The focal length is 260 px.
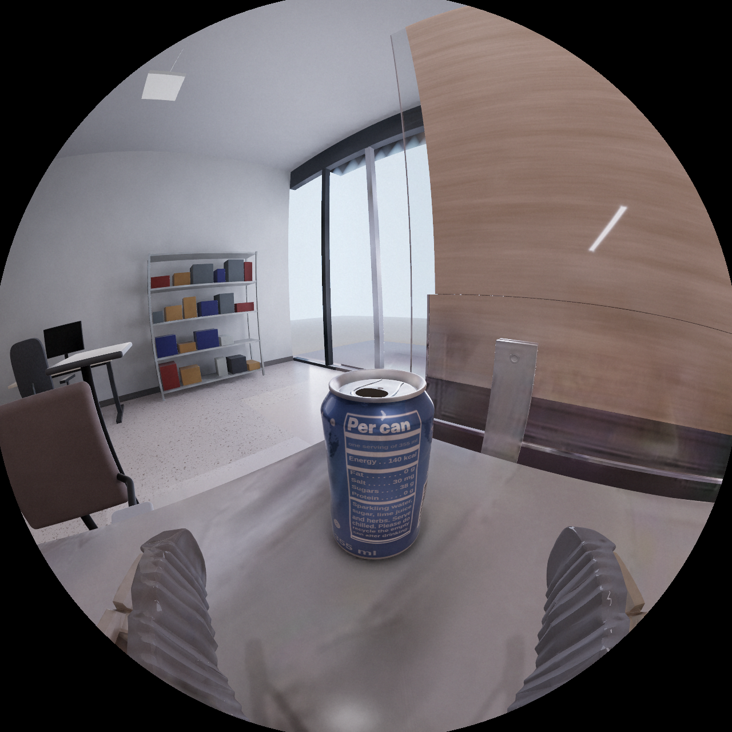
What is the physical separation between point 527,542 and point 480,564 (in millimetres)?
44

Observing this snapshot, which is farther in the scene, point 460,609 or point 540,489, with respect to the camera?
point 540,489

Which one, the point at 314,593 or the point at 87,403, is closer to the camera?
the point at 314,593

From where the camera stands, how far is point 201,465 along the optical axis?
1.487 metres

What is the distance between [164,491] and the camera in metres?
1.152

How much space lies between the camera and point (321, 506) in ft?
0.641

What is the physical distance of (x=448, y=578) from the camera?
0.121 m

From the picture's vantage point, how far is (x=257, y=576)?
120 mm

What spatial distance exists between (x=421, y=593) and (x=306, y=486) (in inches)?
5.66

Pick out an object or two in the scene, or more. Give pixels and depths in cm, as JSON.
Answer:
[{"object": "soda can", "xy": [397, 446], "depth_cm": 11.9}, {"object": "chair", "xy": [93, 457], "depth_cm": 36.0}]

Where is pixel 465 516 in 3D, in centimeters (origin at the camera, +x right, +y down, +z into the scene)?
(8.1, 12.3, 17.6)

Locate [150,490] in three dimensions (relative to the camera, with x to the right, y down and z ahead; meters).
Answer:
(-1.397, 0.809, 1.116)

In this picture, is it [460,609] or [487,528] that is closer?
[460,609]

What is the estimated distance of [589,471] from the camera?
1.642 feet

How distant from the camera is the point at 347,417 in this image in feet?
0.396

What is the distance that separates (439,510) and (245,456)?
1.837m

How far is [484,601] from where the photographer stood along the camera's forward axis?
0.098m

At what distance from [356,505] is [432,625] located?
0.090 metres
